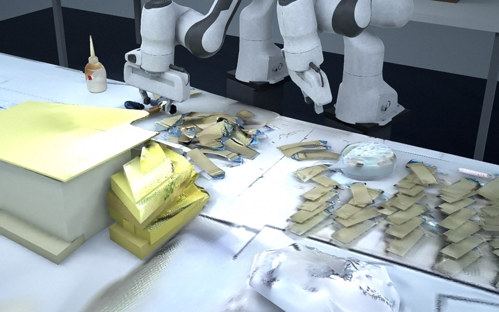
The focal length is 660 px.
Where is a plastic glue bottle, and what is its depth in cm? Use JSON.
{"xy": [96, 73], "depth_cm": 208.7}
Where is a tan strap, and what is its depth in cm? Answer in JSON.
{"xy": [307, 205], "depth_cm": 149.1}
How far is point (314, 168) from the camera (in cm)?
164.2
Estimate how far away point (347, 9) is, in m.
1.49
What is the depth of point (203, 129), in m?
1.77
